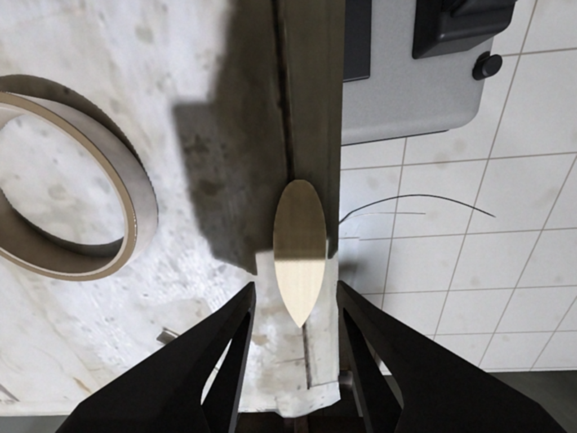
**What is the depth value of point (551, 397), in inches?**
38.0 inches, roughly.

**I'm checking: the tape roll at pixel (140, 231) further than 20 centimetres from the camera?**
No.

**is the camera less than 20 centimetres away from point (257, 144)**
Yes.

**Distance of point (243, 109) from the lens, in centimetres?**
8.8 centimetres, roughly.

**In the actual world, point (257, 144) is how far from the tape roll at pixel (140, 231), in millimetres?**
It comes to 78 millimetres.

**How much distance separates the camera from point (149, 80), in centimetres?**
About 8.4 centimetres.

